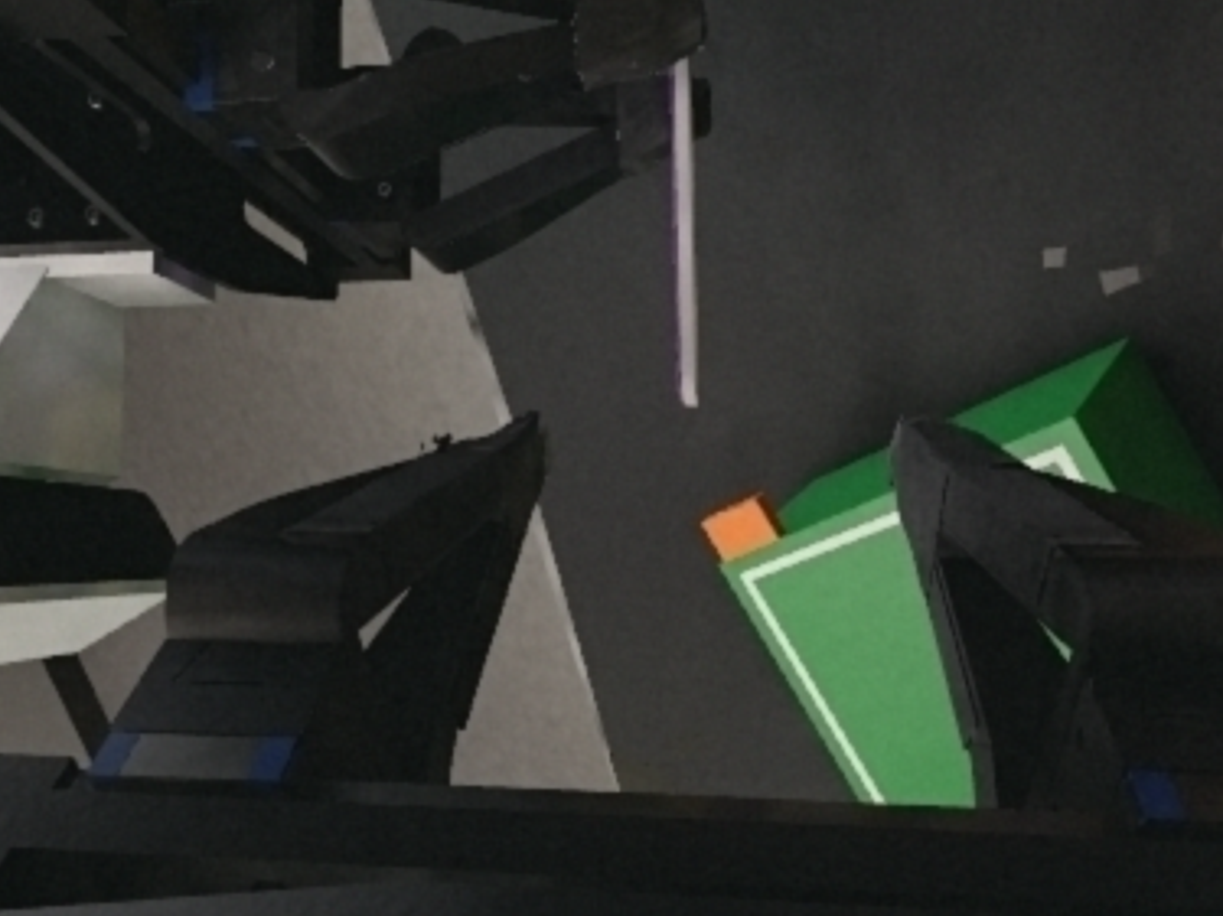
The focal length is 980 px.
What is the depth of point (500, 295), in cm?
52.7
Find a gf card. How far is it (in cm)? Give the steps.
Pixel: (689, 343)
Edge pixels: (680, 62), (688, 403)
Span in the image = √((688 − 680)² + (403 − 62)²) = 341 px
Actual span ≈ 6.6 cm
Distance from the camera = focal length × actual span / span in the image = 980 × 6.6 / 341 = 19.0 cm
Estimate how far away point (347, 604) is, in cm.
10.2
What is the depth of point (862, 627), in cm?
36.3
